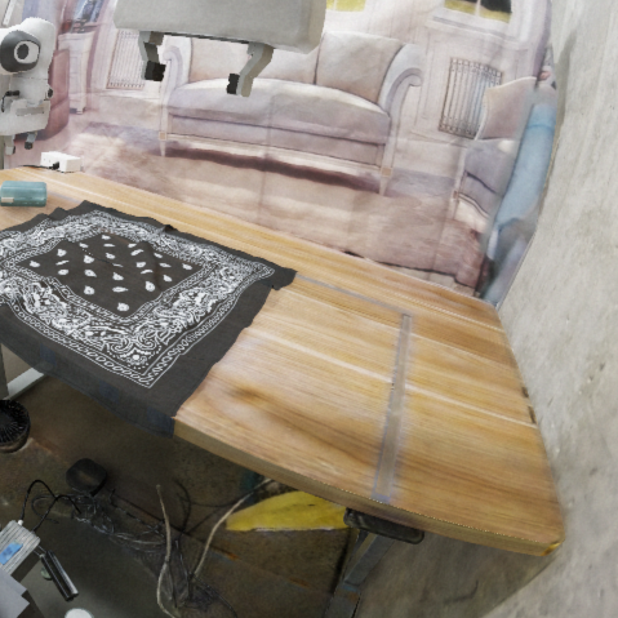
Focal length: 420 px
Find the depth of the white power strip @ (x=58, y=159). [inches]
Answer: 43.5
Tell me how much more distant the teal container @ (x=27, y=192) is than the black bandana @ (x=129, y=279). [inches]
Answer: 5.7
I need the actual distance from the black bandana @ (x=129, y=279) to the white power strip @ (x=58, y=159), not the on-screen one. [inches]
Answer: 32.5
Report the depth value at pixel (x=182, y=170). [inches]
Answer: 42.4
